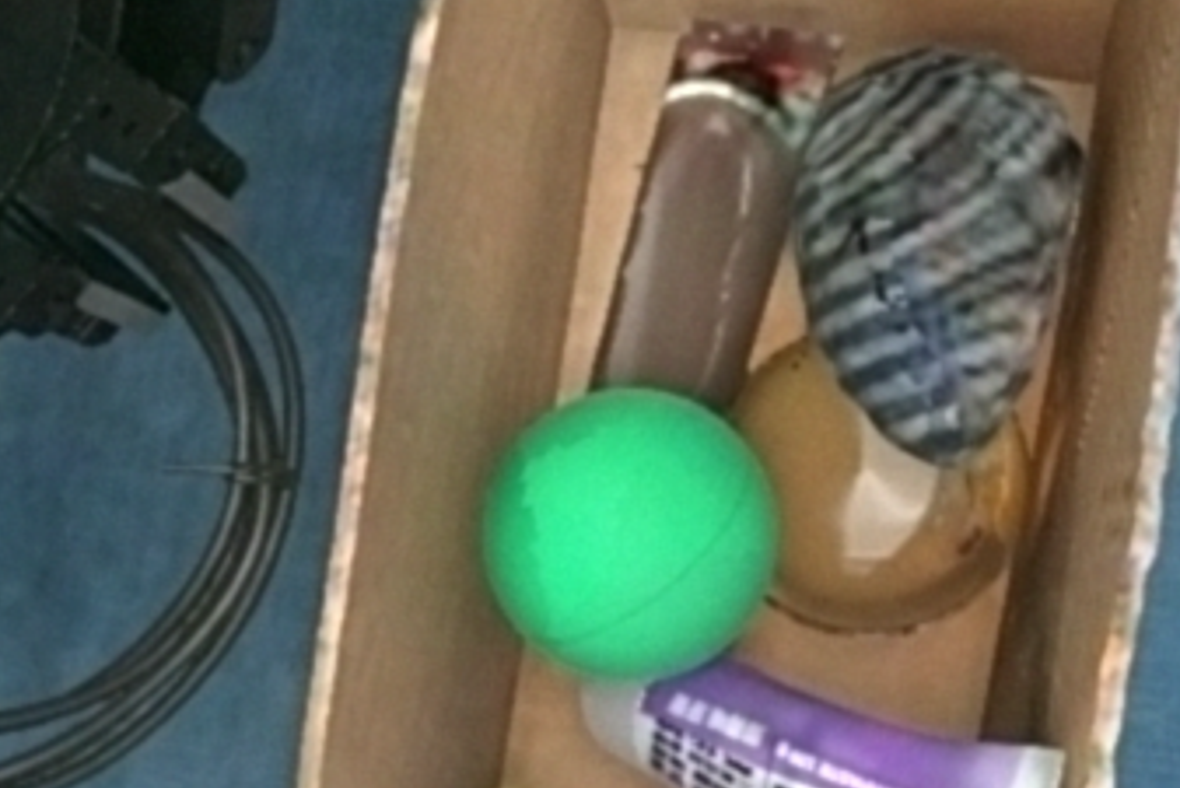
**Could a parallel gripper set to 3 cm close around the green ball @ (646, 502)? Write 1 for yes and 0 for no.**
0

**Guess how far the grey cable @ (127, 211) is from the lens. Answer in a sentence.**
The camera is 35.0 cm from the grey cable @ (127, 211).

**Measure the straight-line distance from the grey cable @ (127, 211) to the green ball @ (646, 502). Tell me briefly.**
approx 13.8 cm

